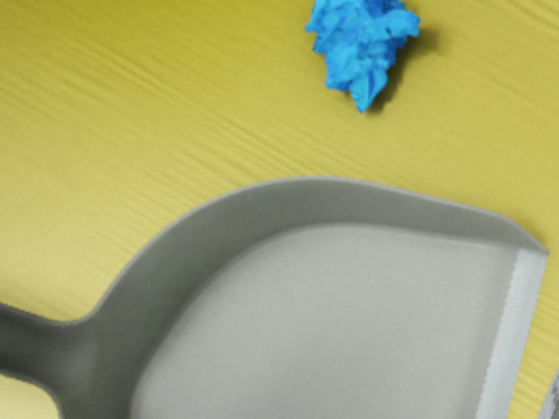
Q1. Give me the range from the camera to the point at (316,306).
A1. 75.0 centimetres

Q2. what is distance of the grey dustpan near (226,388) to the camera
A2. 74.4 centimetres

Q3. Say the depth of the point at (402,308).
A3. 74.9 centimetres

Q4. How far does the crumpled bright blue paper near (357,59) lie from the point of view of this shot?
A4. 75.1 centimetres

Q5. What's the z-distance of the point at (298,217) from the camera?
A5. 74.7 centimetres

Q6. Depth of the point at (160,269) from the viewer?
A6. 71.7 centimetres

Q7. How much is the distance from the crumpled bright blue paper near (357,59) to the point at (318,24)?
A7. 2.5 centimetres

